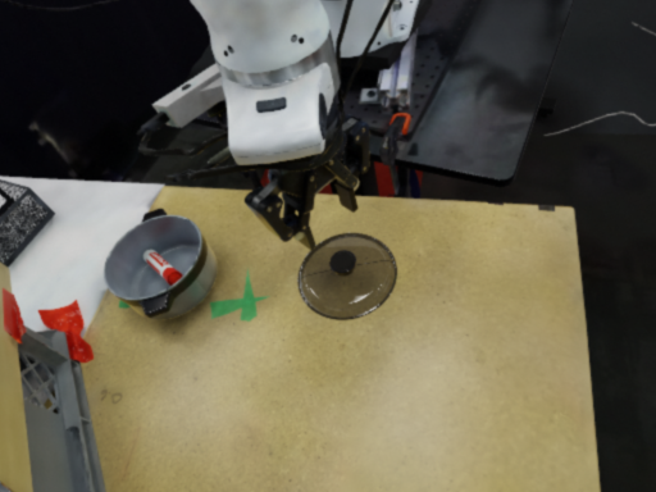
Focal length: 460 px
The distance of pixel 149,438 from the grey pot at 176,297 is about 0.15 m.
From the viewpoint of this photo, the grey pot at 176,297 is 0.56 m away.
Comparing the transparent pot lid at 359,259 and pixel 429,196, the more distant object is pixel 429,196.
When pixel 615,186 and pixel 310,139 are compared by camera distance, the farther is pixel 615,186.
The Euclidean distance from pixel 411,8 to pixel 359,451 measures 0.66 m.
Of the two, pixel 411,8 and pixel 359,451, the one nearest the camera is pixel 359,451.
